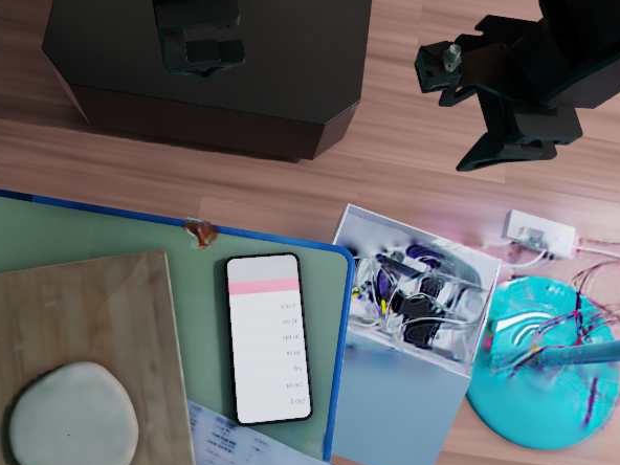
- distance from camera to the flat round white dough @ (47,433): 0.589 m
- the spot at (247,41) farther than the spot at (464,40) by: 0.755 m
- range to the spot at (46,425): 0.591 m
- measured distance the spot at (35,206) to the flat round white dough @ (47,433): 0.218 m
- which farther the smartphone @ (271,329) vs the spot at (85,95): the spot at (85,95)
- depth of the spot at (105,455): 0.591 m
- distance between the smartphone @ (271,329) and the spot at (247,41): 0.789 m
